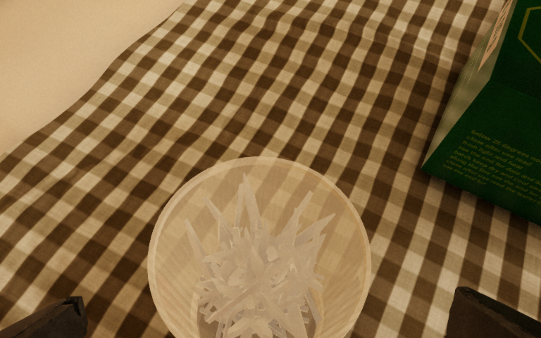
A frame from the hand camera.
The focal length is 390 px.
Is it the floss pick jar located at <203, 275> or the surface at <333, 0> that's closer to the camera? the floss pick jar located at <203, 275>
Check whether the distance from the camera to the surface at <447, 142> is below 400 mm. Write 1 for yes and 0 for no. 1
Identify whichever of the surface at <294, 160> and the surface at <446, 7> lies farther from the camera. the surface at <446, 7>
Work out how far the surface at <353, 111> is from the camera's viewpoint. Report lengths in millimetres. 252 mm
